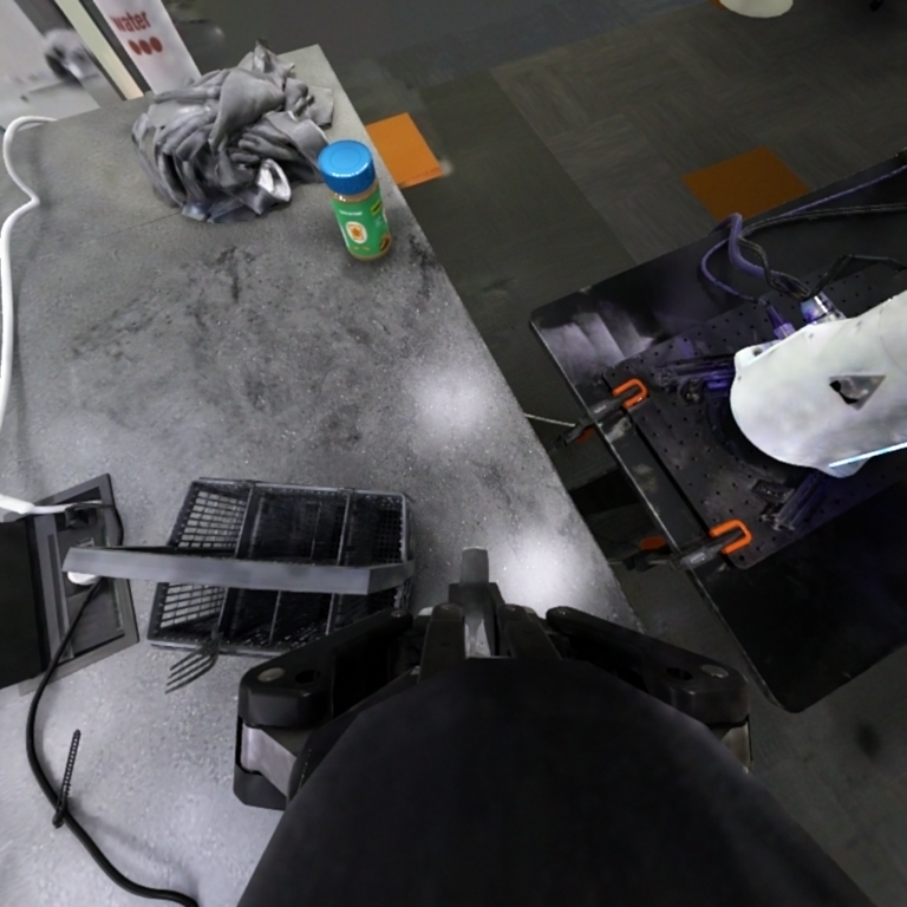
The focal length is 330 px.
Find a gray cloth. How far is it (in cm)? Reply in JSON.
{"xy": [243, 145], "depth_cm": 52.8}
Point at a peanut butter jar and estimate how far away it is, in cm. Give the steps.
Pixel: (363, 224)
Edges: (354, 195), (370, 260)
Apparent span = sqrt((370 - 354)^2 + (260 - 195)^2) = 67 px
Physical span ≈ 9.7 cm
Depth = focal length * physical span / apparent span = 330 * 9.7 / 67 = 47.8 cm
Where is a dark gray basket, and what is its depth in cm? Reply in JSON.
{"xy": [261, 576], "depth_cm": 21.0}
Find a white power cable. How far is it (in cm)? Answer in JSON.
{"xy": [8, 348], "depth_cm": 50.1}
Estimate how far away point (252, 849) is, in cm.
34.2
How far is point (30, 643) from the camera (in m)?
0.394
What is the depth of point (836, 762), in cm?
113.9
